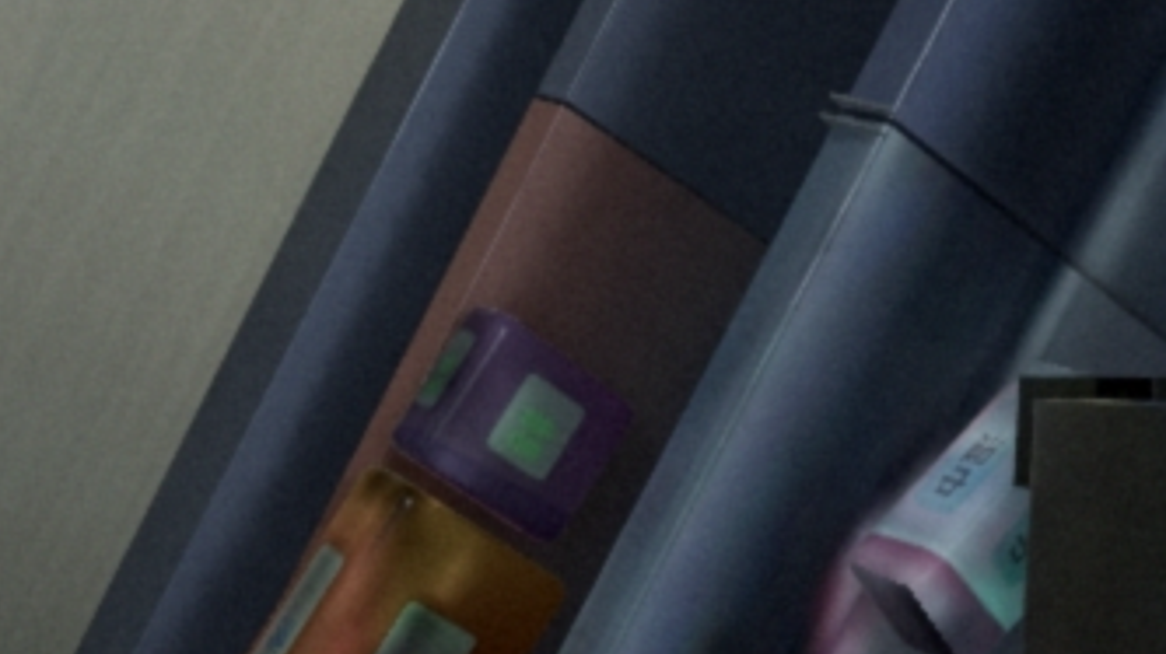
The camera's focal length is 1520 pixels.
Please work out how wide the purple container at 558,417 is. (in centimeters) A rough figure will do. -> 14cm
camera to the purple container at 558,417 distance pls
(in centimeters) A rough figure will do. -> 103cm
